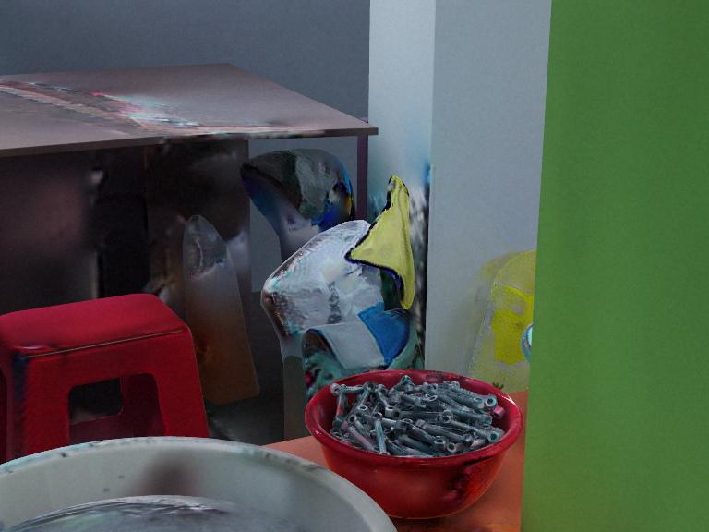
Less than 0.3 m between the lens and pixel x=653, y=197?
No.
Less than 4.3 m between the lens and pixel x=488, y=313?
Yes.
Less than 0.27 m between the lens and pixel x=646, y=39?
No.
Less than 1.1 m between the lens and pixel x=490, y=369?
No.
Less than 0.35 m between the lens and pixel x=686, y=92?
No.
